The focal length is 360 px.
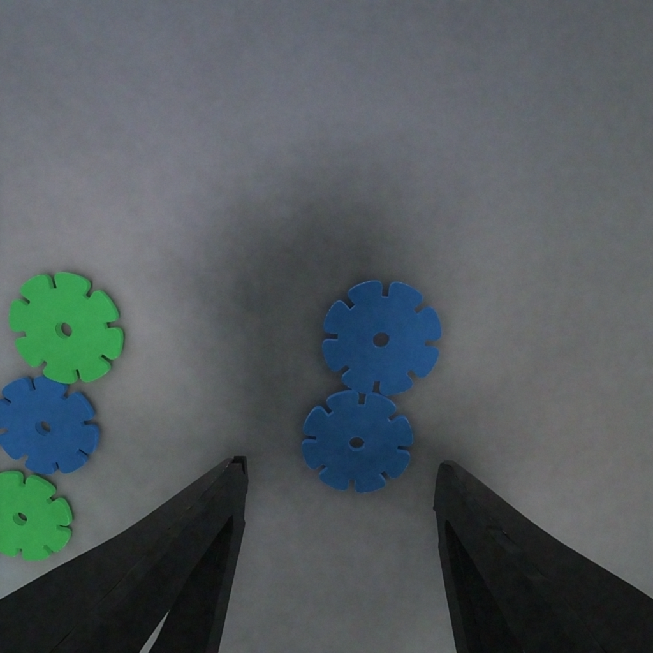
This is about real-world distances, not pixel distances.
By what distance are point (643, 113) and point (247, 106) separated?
0.10 m

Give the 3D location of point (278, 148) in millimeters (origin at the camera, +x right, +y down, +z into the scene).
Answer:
(-12, -46, 93)

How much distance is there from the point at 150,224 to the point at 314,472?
0.09 meters

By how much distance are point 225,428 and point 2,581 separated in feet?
0.34

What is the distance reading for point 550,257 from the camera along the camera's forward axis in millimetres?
95

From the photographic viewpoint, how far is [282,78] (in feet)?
0.29

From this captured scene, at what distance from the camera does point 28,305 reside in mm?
103

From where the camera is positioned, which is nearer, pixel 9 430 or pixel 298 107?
pixel 298 107

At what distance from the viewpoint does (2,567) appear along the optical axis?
4.96 inches

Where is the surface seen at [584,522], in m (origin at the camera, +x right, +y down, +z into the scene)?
(0.080, 0.061, 0.110)

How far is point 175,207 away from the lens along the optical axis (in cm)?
9.7

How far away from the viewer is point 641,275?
9.4 cm

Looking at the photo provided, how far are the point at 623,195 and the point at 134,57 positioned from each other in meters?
0.13

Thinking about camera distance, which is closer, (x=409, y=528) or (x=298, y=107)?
(x=298, y=107)

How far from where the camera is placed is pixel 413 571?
11.7cm

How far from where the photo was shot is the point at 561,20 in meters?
0.08
